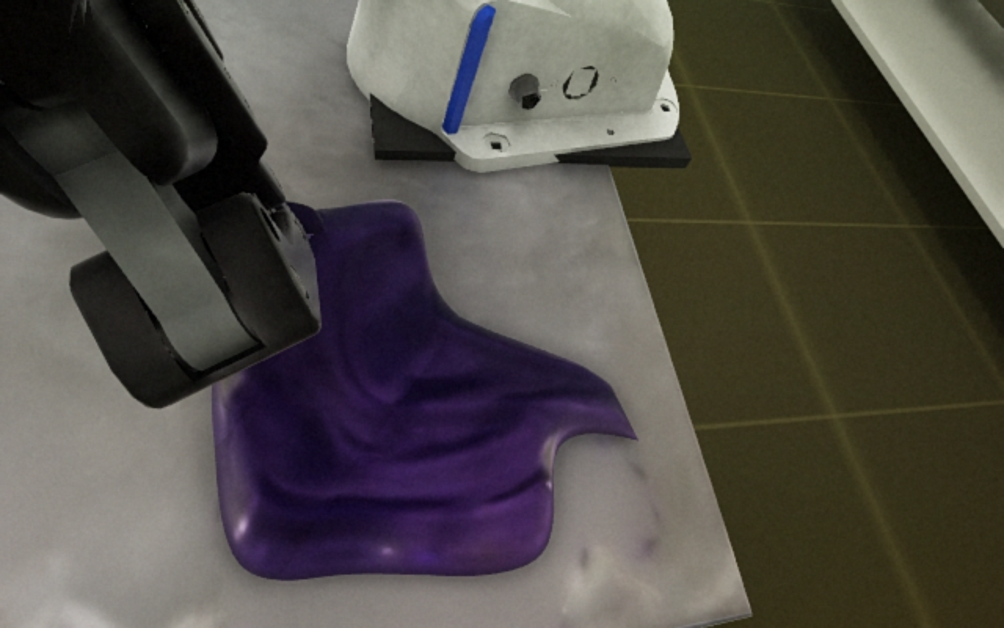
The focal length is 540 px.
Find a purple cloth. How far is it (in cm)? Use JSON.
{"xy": [463, 440], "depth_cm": 23.2}
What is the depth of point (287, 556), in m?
0.198
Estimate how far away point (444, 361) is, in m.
0.245
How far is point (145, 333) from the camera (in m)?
0.075
